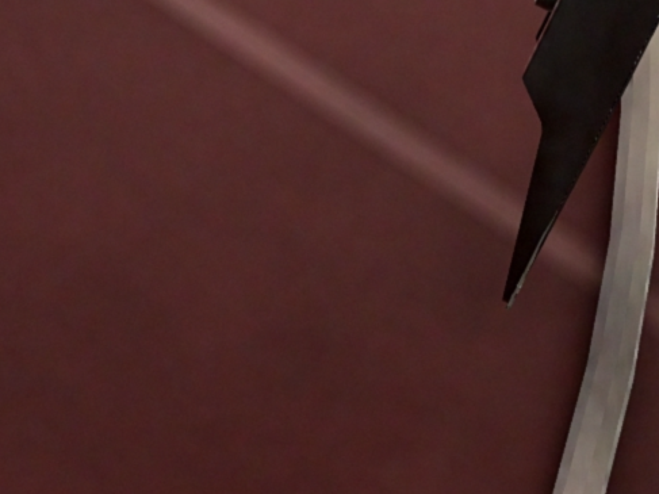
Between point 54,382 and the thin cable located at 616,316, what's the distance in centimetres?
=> 8.7 centimeters
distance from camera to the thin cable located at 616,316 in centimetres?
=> 53.7 centimeters
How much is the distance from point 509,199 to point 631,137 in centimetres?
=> 2.4 centimeters
